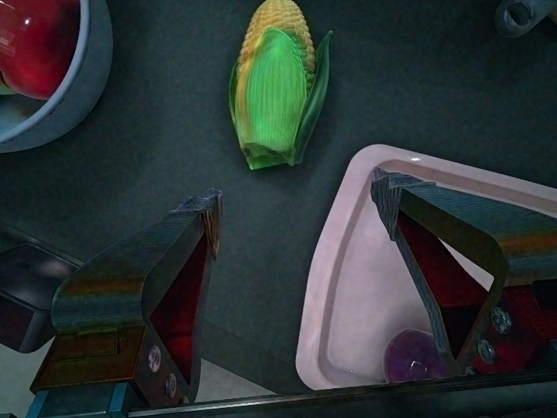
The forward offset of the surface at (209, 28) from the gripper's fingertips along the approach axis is 10.4 cm.
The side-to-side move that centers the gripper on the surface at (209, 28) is 4.1 cm left.
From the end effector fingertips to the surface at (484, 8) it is 16.8 cm.
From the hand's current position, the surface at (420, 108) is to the right.
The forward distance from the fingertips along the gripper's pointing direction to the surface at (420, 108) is 7.3 cm.
